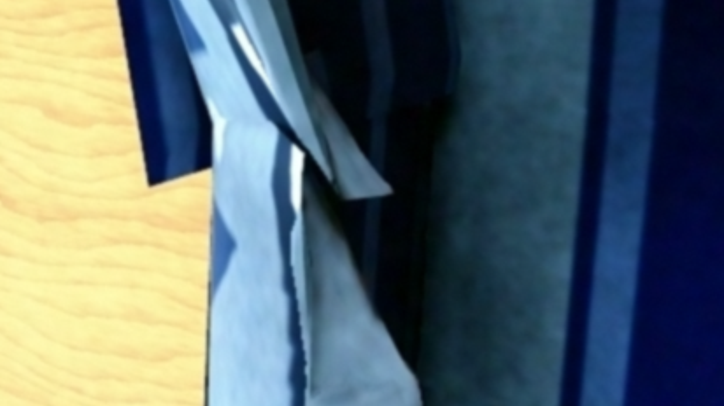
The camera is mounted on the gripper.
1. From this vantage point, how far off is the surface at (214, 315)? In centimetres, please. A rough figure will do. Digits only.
20
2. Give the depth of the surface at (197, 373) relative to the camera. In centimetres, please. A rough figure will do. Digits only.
33
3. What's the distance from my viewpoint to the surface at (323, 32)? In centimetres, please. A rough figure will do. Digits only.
23
